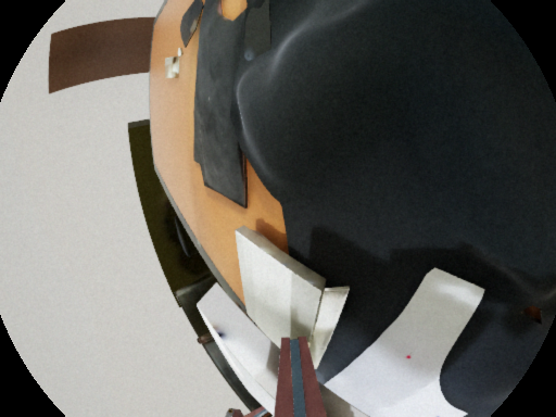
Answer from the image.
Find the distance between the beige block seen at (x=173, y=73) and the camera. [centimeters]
40.1
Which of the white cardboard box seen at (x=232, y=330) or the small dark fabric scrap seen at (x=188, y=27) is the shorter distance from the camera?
white cardboard box
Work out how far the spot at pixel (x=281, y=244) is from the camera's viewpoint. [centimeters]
25.5
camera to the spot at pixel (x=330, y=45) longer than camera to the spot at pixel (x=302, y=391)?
yes
